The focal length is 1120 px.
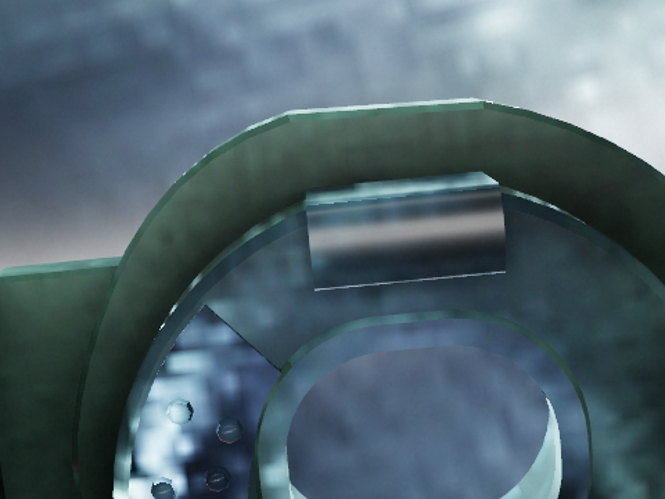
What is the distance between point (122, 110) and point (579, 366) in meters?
0.066

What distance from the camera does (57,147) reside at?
12.2cm

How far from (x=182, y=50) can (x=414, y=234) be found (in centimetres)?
6.0

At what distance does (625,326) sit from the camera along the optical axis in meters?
0.073

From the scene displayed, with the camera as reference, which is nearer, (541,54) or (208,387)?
(208,387)

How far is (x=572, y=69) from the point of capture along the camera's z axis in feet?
0.406

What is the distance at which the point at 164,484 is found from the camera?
2.86 inches

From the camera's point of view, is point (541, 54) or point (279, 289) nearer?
point (279, 289)

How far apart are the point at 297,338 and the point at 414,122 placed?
1.7 centimetres

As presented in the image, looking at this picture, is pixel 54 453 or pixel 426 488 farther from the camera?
pixel 426 488

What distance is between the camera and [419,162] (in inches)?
3.03

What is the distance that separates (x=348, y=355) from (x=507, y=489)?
61mm

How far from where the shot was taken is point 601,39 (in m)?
0.124

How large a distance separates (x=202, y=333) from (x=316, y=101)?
2.20 inches

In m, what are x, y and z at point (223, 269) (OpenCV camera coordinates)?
(-0.007, 0.001, 0.072)

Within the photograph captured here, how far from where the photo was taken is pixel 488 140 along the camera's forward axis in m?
0.077

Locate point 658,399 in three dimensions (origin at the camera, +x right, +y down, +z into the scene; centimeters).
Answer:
(2.1, 1.0, 7.3)

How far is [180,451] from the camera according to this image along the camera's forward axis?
0.073m

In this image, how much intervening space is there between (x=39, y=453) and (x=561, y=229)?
1.59 inches

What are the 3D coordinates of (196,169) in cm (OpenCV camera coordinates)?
(-0.9, -0.5, 7.7)

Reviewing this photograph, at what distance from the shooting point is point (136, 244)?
7.7 centimetres
